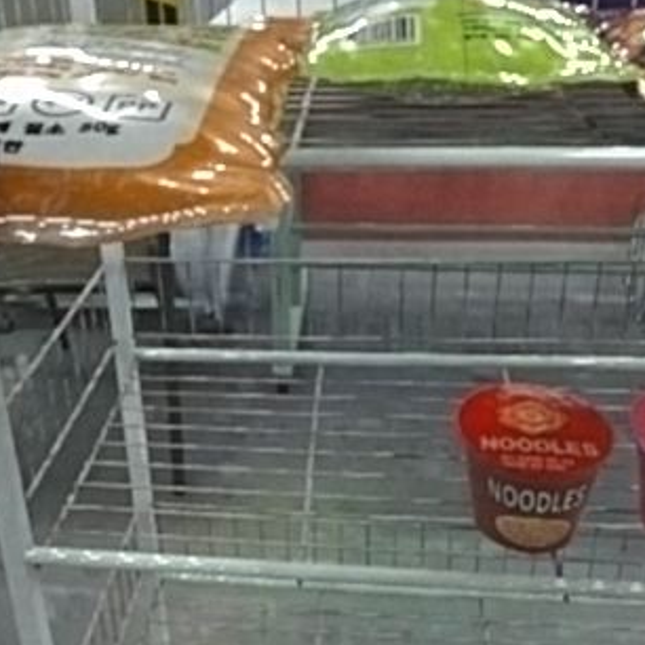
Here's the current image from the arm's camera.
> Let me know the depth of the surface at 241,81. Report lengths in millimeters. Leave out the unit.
246
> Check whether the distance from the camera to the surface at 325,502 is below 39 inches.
No
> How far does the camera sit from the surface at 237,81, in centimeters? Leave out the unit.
24.5
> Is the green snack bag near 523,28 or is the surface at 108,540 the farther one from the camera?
surface at 108,540
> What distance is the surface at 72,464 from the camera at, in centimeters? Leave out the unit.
154.8
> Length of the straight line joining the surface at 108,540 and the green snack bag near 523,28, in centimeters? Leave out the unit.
118.3
